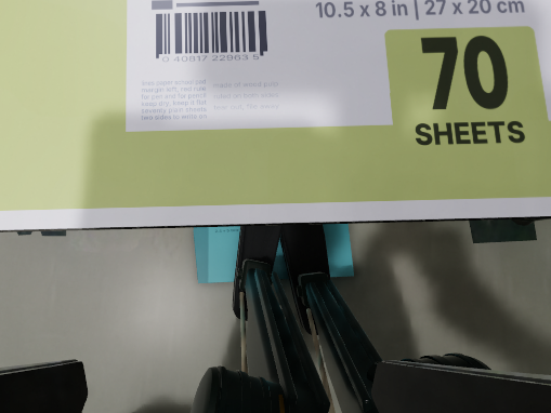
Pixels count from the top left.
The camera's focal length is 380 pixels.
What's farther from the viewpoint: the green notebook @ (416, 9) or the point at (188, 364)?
That would be the point at (188, 364).
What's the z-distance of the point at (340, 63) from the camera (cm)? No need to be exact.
I'd say 11 cm.
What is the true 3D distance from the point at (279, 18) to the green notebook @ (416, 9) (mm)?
About 41 mm apart.
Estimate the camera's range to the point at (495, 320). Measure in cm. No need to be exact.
Depth: 91 cm.
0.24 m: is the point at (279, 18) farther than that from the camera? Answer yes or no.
no
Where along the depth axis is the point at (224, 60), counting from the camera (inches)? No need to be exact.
About 4 in from the camera.
